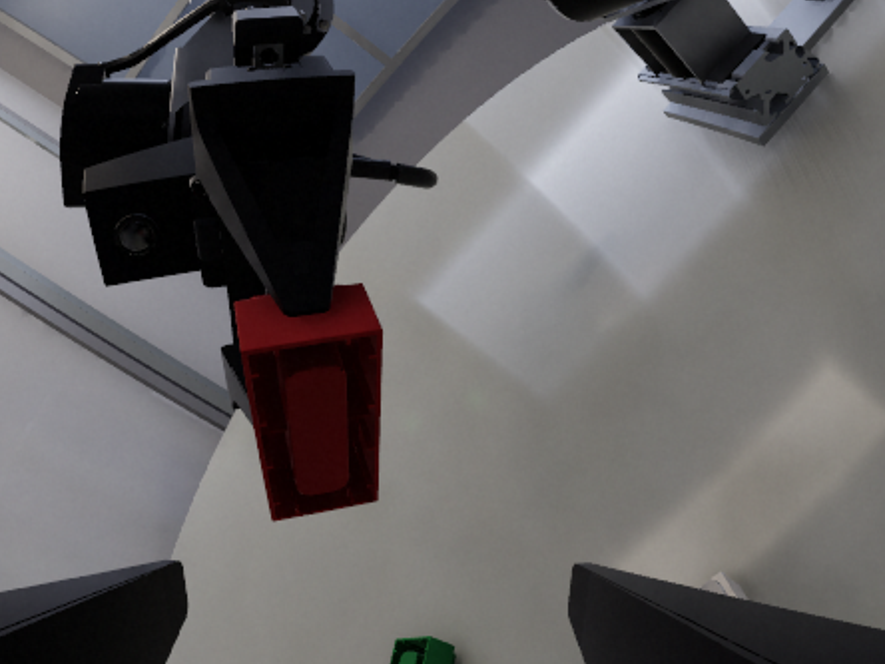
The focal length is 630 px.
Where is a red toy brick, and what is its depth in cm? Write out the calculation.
Location: (331, 427)
Edge pixels: (251, 411), (380, 389)
Apparent size = √((380 - 251)² + (411 - 389)²) = 131 px
Physical size ≈ 3.1 cm
Depth = focal length · physical size / apparent size = 630 · 3.1 / 131 = 14.9 cm
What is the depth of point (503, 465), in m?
0.401
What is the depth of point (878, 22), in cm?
28.7
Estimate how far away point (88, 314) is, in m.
1.336
